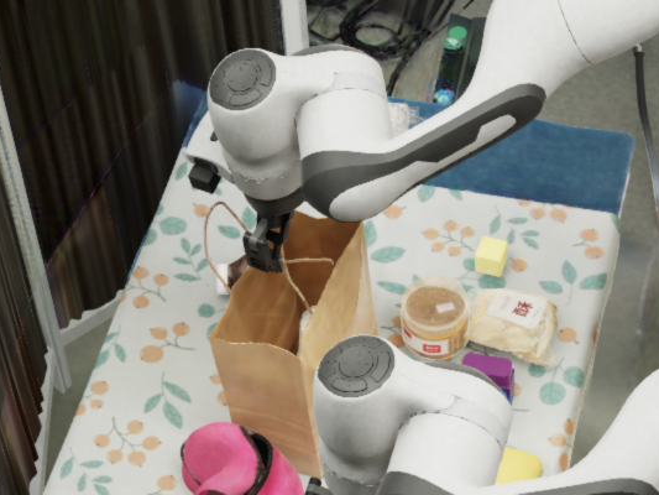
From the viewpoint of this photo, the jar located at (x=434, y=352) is 9 feet away.
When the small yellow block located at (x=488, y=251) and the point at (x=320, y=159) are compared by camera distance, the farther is the small yellow block located at (x=488, y=251).
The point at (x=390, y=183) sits 7 feet from the camera.
